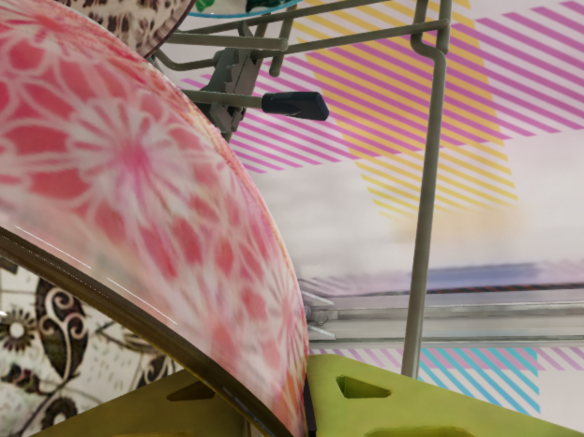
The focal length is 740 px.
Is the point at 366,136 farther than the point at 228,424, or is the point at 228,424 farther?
the point at 366,136

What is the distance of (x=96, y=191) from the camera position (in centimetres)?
6.0

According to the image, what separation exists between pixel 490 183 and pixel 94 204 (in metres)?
0.41

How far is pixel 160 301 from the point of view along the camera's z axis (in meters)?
0.06

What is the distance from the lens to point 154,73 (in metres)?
0.08

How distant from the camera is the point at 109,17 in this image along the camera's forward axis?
161 mm

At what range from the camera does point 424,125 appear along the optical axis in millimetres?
412

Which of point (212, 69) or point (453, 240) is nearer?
point (212, 69)

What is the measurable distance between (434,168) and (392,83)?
0.17 meters

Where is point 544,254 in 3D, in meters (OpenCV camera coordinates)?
(0.167, 0.023, 0.493)

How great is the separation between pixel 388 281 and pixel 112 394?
1.388ft

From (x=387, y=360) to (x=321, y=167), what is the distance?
188 mm

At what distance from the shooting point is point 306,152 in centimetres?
44.6

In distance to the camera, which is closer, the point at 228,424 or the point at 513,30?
the point at 228,424

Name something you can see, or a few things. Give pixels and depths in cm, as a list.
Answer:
- wire dish rack (229, 64): 29.4 cm

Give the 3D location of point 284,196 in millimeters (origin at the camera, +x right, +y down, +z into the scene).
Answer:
(-5, -15, 484)

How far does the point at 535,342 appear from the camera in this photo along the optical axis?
51.8 centimetres

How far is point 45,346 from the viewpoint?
0.15m
